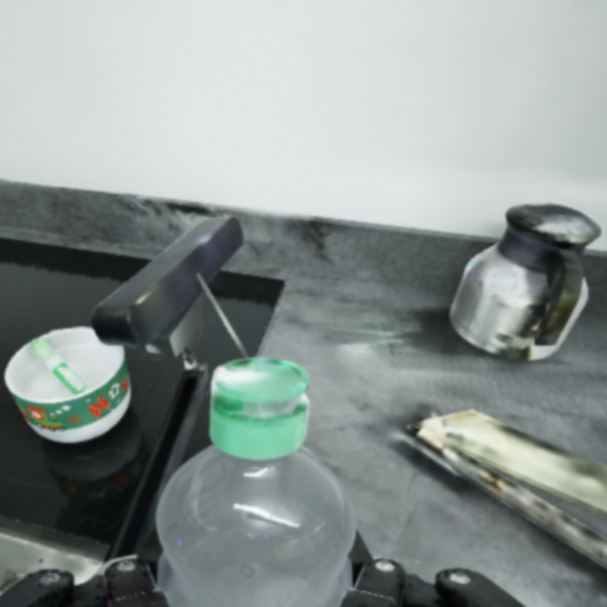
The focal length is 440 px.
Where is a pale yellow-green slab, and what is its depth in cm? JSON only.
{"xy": [513, 452], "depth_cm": 49.3}
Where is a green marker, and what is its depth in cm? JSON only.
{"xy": [67, 378], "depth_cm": 49.2}
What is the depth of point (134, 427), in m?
0.53
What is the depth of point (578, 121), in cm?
59.9
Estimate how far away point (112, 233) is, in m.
0.87
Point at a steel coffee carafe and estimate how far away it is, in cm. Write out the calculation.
Pixel: (530, 269)
Edge pixels: (500, 355), (554, 205)
Apparent size = √((554 − 500)² + (355 − 205)²) = 159 px
Real size ≈ 21.3 cm
Depth = focal length × real size ÷ apparent size = 440 × 21.3 ÷ 159 = 58.9 cm
